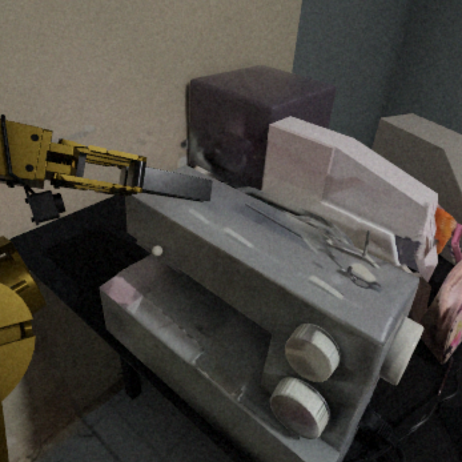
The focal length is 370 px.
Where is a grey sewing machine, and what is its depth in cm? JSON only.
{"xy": [301, 316], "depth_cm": 39.8}
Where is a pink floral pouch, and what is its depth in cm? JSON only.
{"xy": [438, 321], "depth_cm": 62.7}
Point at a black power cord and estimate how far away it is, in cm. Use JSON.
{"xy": [374, 426], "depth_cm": 51.5}
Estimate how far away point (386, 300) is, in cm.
39.5
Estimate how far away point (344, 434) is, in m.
0.424
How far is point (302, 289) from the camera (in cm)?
39.8
